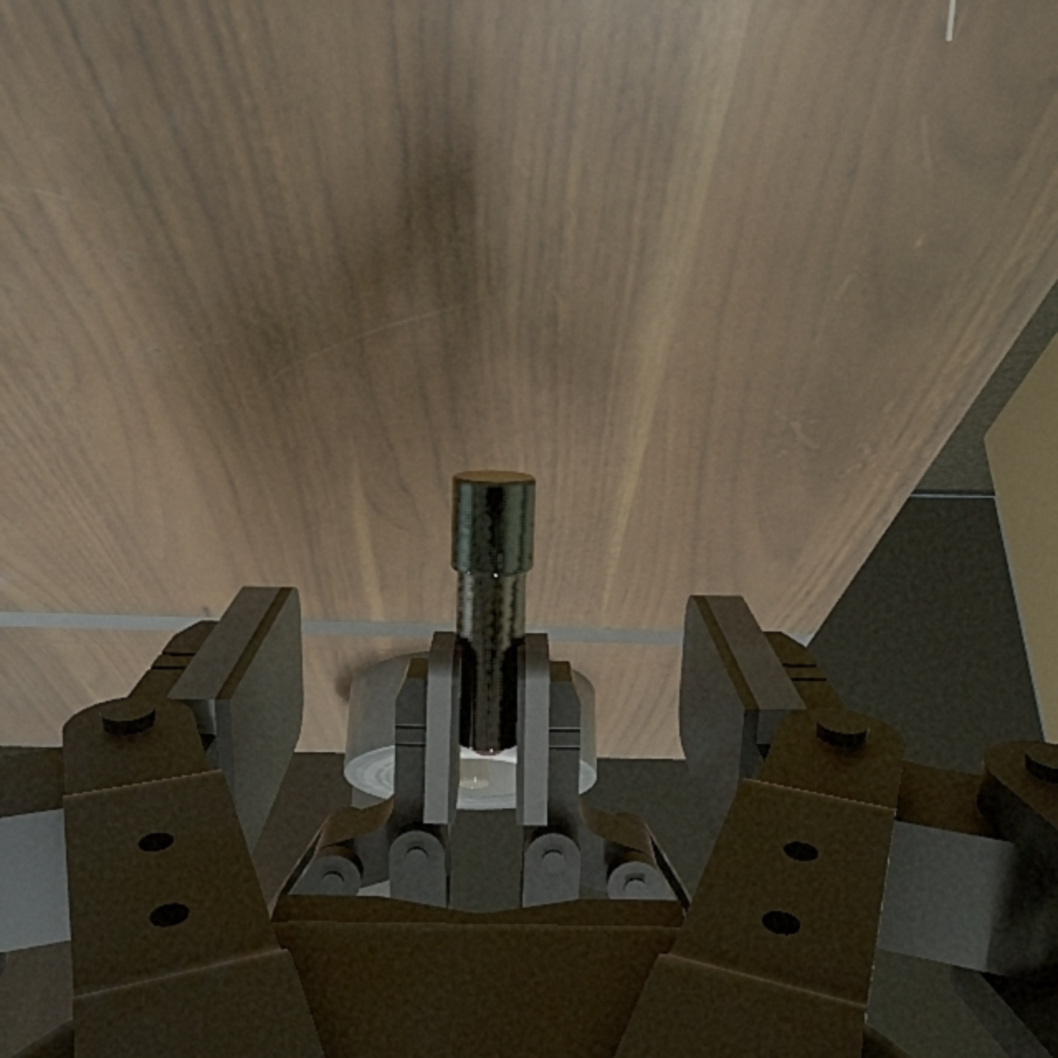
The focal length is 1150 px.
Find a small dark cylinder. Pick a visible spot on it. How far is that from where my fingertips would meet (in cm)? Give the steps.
Where the fingertips would meet: pixel (492, 667), depth ≈ 15.4 cm
Small dark cylinder: pixel (488, 526), depth ≈ 23.6 cm
Ahead = object depth - fingertip depth = 23.6 - 15.4 = 8.2 cm
Right of the fingertips ≈ -0.3 cm
Down from the fingertips ≈ -1.9 cm
Distance = sqrt(ahead^2 + right^2 + down^2) = sqrt(8.2^2 + (-0.3)^2 + (-1.9)^2) = 8.4 cm
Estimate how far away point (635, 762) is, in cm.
192.5
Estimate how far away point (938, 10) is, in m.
0.254
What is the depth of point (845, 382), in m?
0.381
